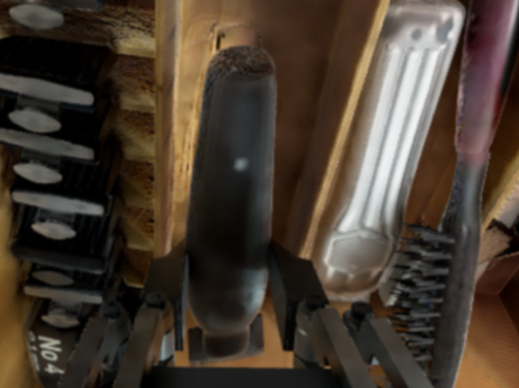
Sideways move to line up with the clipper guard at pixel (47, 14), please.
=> 6.9 cm left.
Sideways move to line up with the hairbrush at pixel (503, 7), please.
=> 10.5 cm right.
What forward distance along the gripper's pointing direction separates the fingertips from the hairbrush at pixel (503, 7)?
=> Approx. 1.0 cm.
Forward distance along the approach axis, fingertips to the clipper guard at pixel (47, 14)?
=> Approx. 0.7 cm.
